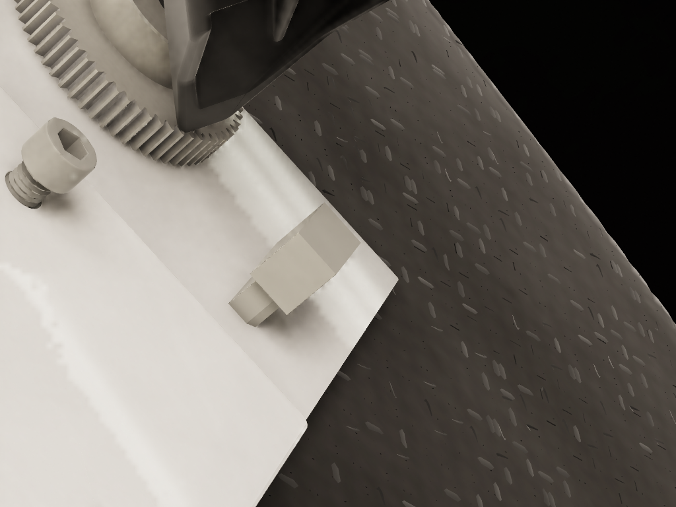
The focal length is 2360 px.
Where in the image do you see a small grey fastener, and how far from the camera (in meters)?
(66, 154), 0.451 meters

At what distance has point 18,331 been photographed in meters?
0.430

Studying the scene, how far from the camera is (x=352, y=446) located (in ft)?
1.772

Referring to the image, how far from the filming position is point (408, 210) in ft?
2.107

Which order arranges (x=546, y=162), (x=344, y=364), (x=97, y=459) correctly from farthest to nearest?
(x=546, y=162) → (x=344, y=364) → (x=97, y=459)

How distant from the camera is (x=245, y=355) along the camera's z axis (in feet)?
1.593

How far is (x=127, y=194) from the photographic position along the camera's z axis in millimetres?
520

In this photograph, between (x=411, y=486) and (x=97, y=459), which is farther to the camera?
(x=411, y=486)

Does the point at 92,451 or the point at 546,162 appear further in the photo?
the point at 546,162

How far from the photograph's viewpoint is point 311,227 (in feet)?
1.693

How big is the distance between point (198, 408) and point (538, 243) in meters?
0.250

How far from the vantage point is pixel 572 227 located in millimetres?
718

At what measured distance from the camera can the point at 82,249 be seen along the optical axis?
1.521 feet

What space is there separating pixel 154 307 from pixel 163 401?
0.026 meters

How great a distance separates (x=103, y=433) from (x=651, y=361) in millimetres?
303

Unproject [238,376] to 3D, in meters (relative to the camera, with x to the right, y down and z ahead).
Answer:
(-0.020, 0.025, 0.478)

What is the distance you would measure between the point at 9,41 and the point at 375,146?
0.154 meters

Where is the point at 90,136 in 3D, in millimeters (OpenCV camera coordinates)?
(-55, -26, 523)
